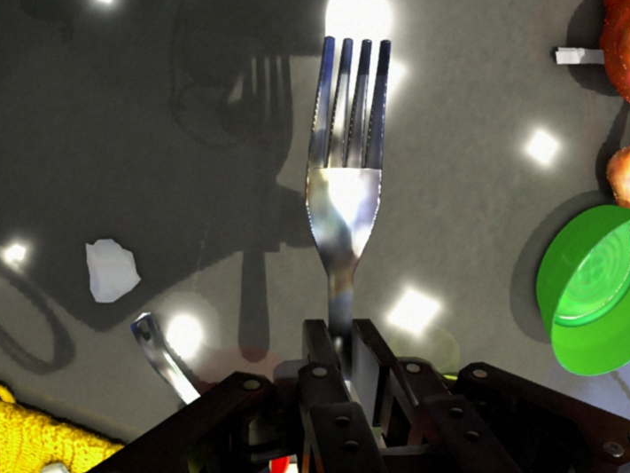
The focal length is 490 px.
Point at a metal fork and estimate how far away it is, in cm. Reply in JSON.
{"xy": [347, 216], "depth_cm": 16.1}
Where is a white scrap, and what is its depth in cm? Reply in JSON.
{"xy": [112, 275], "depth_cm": 29.1}
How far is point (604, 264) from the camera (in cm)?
27.7
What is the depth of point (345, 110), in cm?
14.6
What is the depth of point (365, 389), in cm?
14.6
